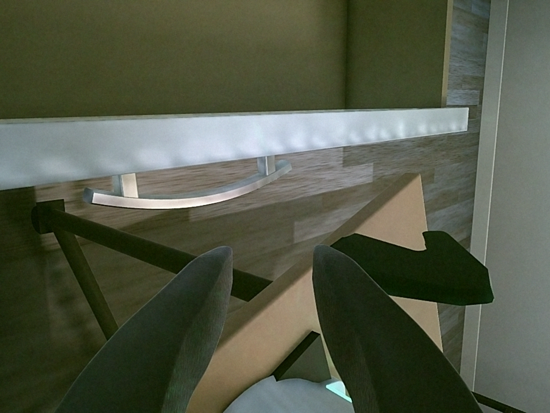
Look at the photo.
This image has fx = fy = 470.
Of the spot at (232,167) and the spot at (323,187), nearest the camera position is the spot at (232,167).
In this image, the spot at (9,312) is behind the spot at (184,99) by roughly 625 millimetres.
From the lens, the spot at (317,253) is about 146 millimetres away.
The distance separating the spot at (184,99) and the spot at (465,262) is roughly 213 millimetres.
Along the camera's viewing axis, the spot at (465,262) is 310 millimetres out.
